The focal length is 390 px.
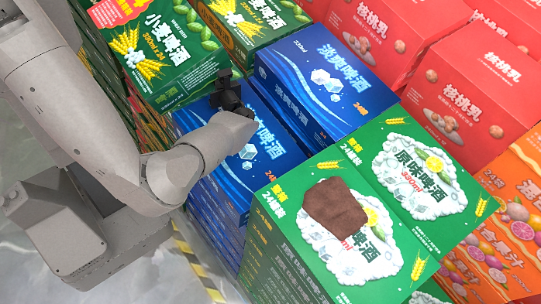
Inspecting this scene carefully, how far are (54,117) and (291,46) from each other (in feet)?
2.654

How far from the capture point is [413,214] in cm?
99.8

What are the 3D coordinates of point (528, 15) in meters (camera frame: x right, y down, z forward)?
(0.772, -0.410, 1.132)

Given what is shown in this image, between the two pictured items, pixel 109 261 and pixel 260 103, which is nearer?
pixel 260 103

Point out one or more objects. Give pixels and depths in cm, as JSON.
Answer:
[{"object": "green box", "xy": [337, 271], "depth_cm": 89.3}]

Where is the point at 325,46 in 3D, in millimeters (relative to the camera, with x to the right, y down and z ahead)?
(180, -347, 1262)

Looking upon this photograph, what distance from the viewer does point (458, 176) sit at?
1.067 metres

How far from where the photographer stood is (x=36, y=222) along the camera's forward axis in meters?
1.488

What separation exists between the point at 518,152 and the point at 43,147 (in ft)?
4.419

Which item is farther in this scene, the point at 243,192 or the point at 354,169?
the point at 243,192

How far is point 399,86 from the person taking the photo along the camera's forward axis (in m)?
1.336

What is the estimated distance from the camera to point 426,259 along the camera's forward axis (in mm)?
932

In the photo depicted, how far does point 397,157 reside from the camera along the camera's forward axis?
1079 millimetres

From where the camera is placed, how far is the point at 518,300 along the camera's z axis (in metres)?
1.803

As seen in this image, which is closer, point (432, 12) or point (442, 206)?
point (442, 206)

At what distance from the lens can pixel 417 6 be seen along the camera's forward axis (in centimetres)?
114.9

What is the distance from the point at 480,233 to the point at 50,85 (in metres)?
1.337

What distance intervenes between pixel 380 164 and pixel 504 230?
1.696 feet
